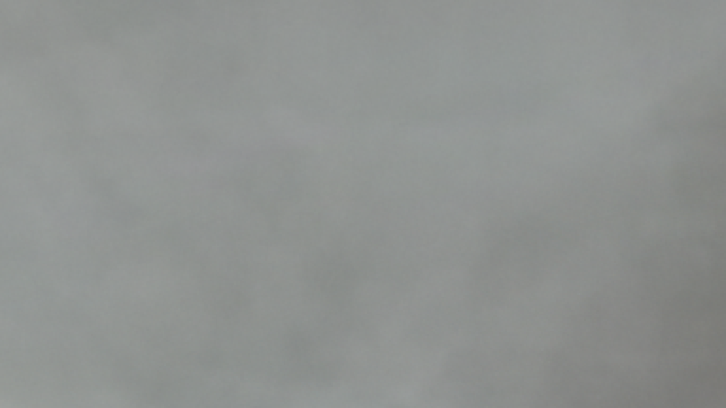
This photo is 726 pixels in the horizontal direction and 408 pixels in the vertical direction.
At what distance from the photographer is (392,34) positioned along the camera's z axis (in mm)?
95

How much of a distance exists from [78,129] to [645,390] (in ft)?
0.221

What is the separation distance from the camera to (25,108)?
0.103 meters

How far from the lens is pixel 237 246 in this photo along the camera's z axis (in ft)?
0.376

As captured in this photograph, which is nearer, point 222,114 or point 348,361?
point 222,114

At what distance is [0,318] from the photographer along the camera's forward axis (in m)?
0.124

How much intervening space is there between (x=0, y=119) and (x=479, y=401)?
6.1 cm

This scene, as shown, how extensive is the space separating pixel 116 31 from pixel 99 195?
2.0 centimetres

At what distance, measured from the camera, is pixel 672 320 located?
12.0 cm

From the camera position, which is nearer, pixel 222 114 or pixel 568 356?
pixel 222 114

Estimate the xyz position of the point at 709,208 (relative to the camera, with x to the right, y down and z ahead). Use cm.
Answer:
(3.2, 0.0, 10.8)

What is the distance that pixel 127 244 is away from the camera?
0.115m

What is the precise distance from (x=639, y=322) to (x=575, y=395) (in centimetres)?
1.4

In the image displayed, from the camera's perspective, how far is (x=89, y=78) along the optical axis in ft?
0.328

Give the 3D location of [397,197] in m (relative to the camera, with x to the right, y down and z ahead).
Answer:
(0.003, -0.001, 0.109)

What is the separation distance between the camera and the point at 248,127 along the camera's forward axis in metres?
0.103

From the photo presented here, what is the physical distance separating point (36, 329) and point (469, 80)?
57 millimetres

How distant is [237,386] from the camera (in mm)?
132

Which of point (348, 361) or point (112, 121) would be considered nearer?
point (112, 121)

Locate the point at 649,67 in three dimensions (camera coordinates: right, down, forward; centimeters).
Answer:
(2.3, -1.1, 9.7)
